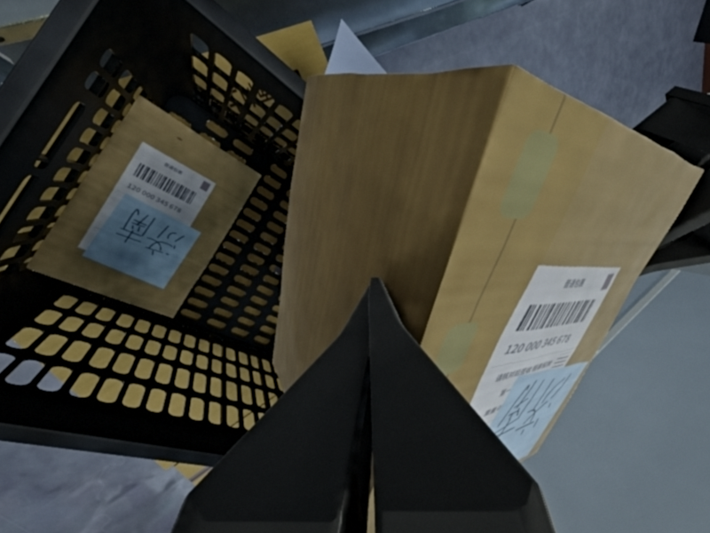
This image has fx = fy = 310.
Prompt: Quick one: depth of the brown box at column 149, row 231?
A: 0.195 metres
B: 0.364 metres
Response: B

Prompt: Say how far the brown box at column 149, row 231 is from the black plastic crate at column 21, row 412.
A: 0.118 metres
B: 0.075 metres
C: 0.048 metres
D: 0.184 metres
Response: D

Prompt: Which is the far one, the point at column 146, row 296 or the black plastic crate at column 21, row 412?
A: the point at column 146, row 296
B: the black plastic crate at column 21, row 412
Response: A

